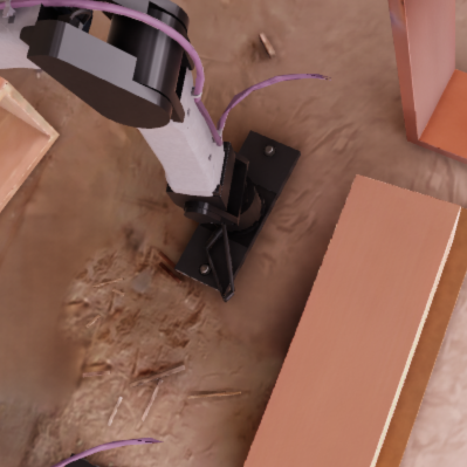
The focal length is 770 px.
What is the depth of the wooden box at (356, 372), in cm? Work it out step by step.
Actual span ≈ 12.0 cm
Endpoints: (289, 346), (401, 389)
Span in pixels = √((401 - 289)² + (389 - 346)²) = 120 px
Depth = focal length × actual span / span in pixels = 770 × 12.0 / 120 = 77.0 cm
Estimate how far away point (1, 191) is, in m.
1.036
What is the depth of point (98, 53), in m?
0.574
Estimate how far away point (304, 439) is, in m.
0.756
